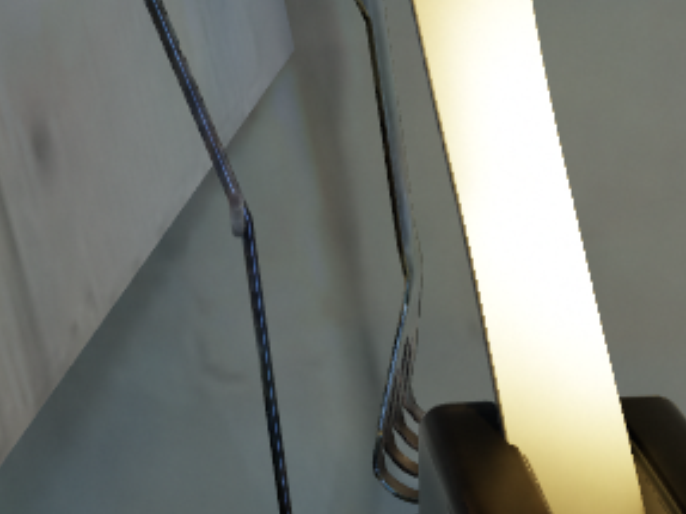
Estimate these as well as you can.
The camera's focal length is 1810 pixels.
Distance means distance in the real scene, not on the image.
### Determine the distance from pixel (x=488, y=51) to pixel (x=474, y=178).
approx 0.016 meters

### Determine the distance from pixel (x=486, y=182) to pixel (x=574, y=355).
approx 0.020 meters

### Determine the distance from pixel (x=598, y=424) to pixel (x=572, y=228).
approx 0.020 meters

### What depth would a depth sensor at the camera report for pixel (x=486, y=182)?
Pixel (x=486, y=182) sits about 0.170 meters away.

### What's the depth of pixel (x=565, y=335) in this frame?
About 0.161 meters from the camera.

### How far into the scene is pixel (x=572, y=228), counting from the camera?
I'd estimate 0.168 meters.

